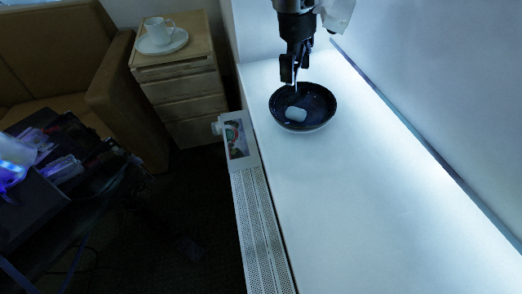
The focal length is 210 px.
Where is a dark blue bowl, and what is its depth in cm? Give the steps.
Pixel: (322, 106)
Edge pixels: (269, 107), (336, 107)
Apparent span = 336 - 269 = 67 px
True span ~ 18.6 cm
Depth = focal length * true span / apparent span = 210 * 18.6 / 67 = 58.3 cm
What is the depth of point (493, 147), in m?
0.36
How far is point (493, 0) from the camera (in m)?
0.32
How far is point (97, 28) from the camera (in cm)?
115.7
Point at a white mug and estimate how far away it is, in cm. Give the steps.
Pixel: (154, 31)
Edge pixels: (150, 35), (174, 22)
Apparent span = sqrt((174 - 150)**2 + (35 - 22)**2) = 27 px
True span ~ 13.1 cm
Depth = focal length * true span / apparent span = 210 * 13.1 / 27 = 101.9 cm
